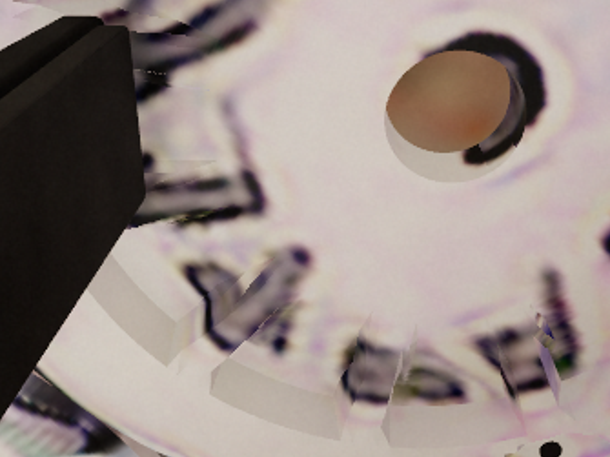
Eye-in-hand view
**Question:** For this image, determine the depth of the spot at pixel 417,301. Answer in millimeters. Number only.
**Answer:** 119

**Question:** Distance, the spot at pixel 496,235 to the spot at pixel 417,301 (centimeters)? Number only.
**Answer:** 1.3

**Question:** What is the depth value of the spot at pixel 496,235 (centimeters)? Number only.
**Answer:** 11.4

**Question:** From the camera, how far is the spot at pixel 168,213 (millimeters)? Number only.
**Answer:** 114

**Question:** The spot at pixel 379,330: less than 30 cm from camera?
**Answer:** Yep

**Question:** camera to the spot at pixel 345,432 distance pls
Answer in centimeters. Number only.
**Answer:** 13.2

